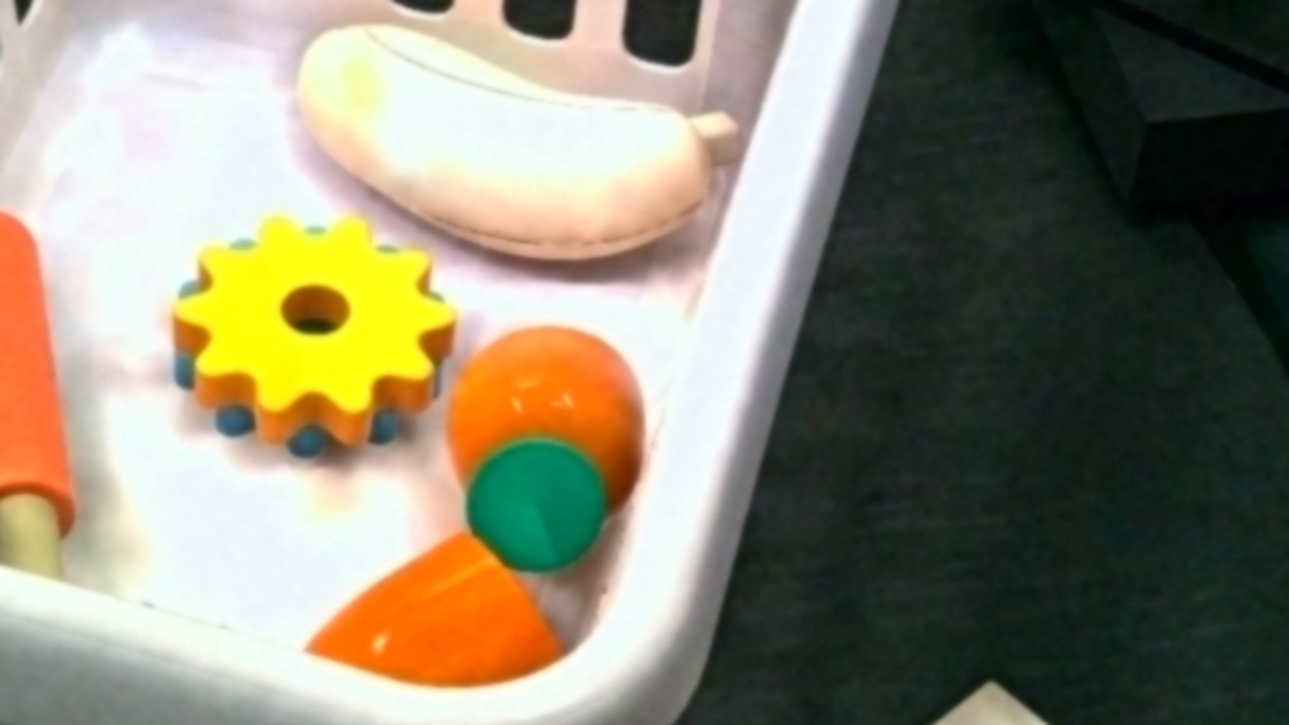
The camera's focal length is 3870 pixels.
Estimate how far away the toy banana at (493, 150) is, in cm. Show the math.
Actual size ≈ 8.4 cm
Edges: (299, 99), (701, 205)
Size in pixels = sqrt((701 - 299)^2 + (205 - 99)^2) = 416 px
Depth = focal length * actual size / size in pixels = 3870 * 8.4 / 416 = 78.1 cm
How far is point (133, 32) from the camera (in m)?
0.816
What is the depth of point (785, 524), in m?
0.741
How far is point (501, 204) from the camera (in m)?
0.758
